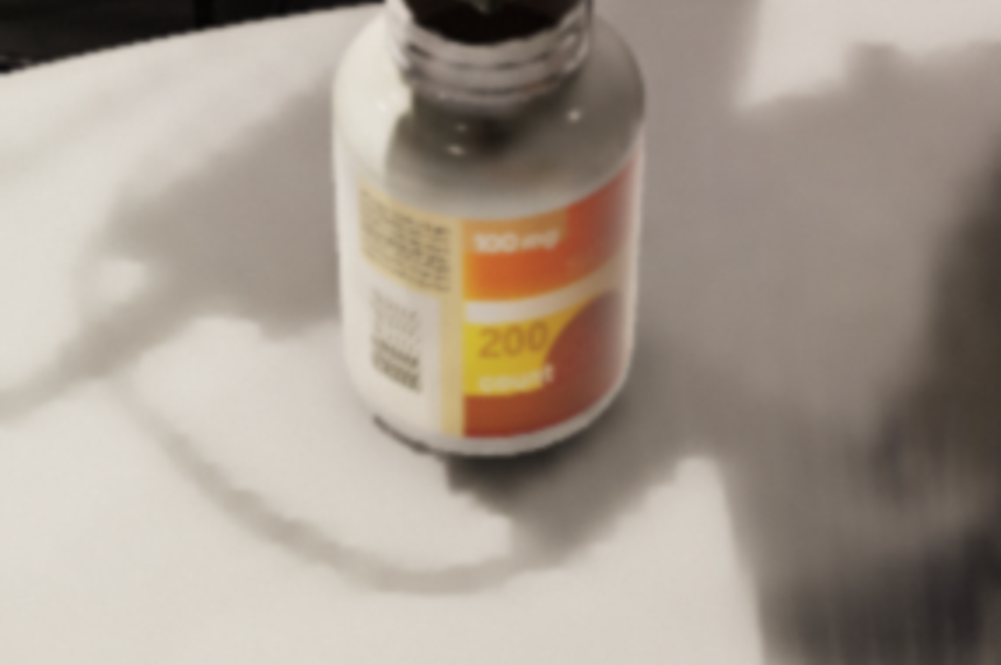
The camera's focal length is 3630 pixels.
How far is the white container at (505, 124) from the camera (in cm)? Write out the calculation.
Real size: about 5.5 cm
Edge pixels: (336, 189), (640, 189)
Size in the image = 640 - 336 = 304 px
Depth = focal length * real size / size in the image = 3630 * 5.5 / 304 = 65.7 cm
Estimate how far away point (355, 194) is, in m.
0.650
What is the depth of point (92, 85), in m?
0.754
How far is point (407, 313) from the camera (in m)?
0.659
